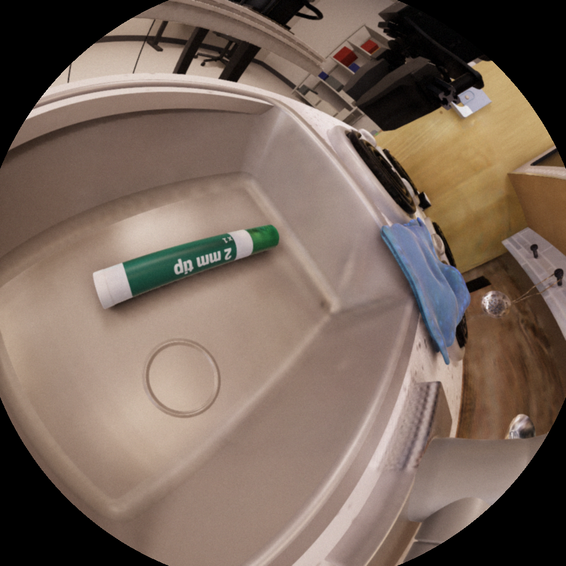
Can you see whether the hanging strainer ladle at (506,305) or the spot at (284,57) is farther from the camera? the spot at (284,57)
Find the distance between the green marker at (174,267) and the camera. (Unit: cm) No need to be exact. about 9cm
Is the spot at (356,139) or is the blue cloth at (413,257) the farther one from the camera? the spot at (356,139)
